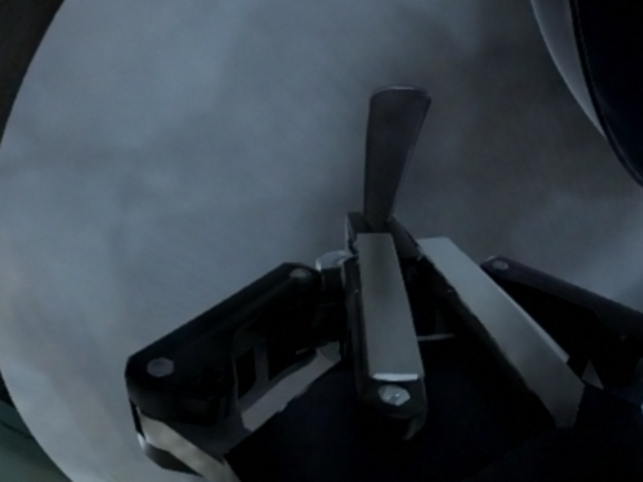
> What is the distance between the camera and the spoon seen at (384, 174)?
Maybe 145 mm.
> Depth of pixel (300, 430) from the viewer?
Pixel (300, 430) sits about 76 mm away.
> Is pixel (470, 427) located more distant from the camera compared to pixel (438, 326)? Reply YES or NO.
NO
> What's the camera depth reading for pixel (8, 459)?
Roughly 1025 mm.
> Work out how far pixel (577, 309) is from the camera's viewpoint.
Depth: 106 mm.
